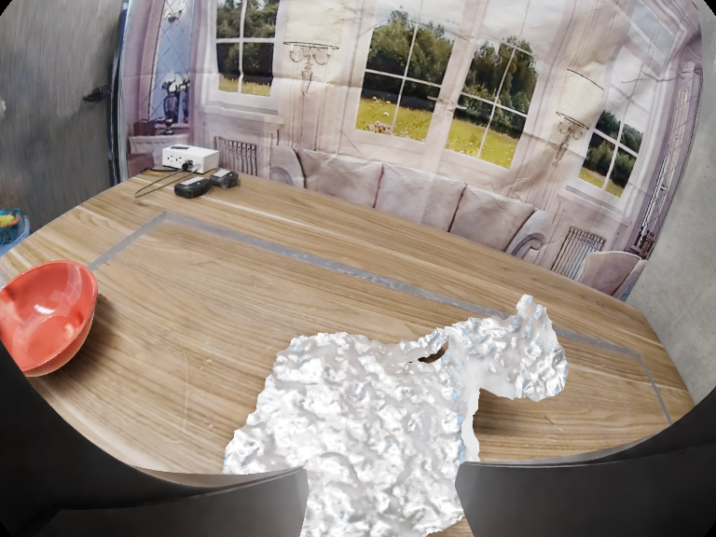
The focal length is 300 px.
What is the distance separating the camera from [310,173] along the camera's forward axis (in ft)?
2.173

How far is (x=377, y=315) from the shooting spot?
394 mm

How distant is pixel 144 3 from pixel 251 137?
541 mm

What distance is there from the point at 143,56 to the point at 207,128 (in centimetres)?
30.0

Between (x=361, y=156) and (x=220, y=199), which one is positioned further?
(x=361, y=156)

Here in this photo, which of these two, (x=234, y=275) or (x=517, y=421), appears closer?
(x=517, y=421)

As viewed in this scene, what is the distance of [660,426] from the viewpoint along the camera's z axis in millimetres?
294

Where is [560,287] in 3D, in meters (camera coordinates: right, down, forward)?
(0.485, 0.046, 0.608)

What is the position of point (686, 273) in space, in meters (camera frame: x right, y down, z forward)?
(0.938, 0.015, 0.491)

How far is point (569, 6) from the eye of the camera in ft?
1.055

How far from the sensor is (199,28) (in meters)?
0.492

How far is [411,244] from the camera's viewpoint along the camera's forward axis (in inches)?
22.81

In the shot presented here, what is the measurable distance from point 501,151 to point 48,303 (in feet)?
2.691

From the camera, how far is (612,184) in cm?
54.7

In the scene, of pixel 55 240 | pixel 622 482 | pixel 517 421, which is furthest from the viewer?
pixel 55 240

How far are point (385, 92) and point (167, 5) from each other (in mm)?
637

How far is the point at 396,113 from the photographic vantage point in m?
0.543

